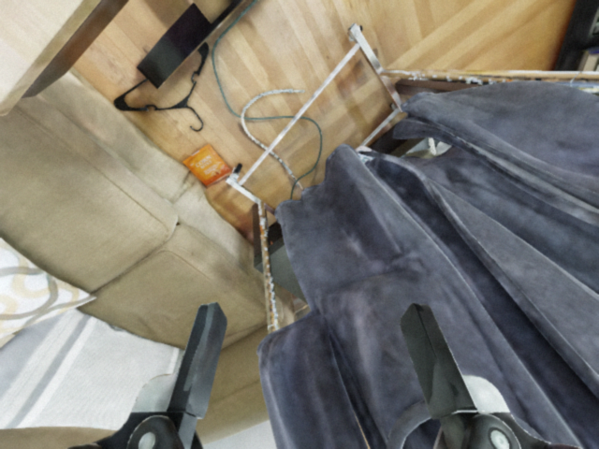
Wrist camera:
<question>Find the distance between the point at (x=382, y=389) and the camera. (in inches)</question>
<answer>about 6.5 inches</answer>
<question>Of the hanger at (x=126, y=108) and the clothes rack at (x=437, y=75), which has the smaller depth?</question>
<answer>the clothes rack</answer>
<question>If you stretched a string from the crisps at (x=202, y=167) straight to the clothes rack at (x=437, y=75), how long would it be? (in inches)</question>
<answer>about 35.2 inches</answer>
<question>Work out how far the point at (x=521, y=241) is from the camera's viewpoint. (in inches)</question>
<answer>about 9.5 inches</answer>
